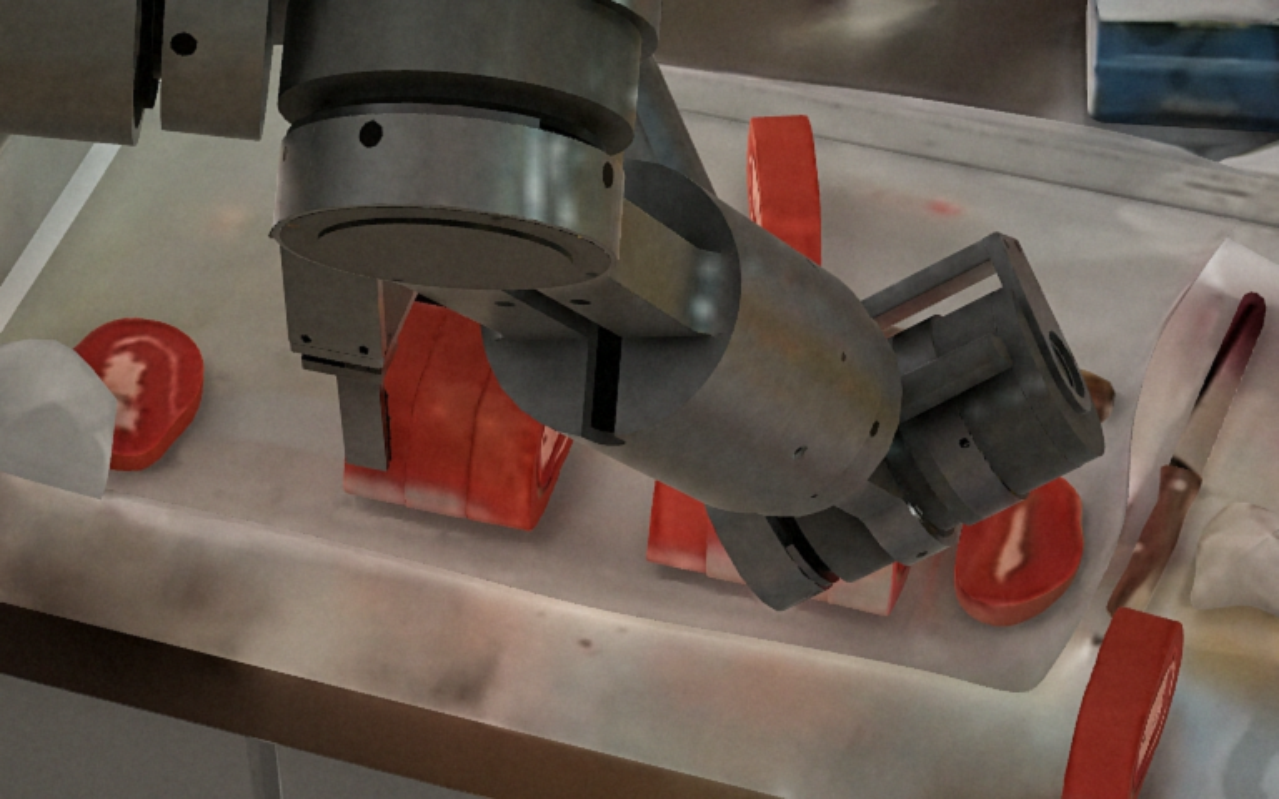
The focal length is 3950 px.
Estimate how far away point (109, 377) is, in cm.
190.2
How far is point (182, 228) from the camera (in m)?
2.00
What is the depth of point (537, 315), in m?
1.31
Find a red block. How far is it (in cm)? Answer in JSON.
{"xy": [442, 388], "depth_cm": 182.7}
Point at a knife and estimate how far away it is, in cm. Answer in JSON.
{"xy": [1249, 322], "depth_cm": 194.4}
